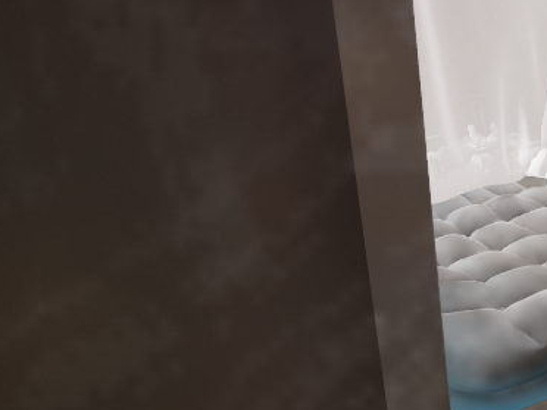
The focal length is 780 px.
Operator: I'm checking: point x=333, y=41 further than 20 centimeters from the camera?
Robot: yes
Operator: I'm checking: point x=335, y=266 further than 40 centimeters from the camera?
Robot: yes
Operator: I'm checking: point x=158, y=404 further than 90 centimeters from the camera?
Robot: no
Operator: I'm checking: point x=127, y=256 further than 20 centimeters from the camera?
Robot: yes
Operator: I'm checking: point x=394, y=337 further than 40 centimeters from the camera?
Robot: yes
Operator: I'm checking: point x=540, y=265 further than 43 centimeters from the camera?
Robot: yes
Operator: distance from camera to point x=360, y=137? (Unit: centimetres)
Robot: 55.9
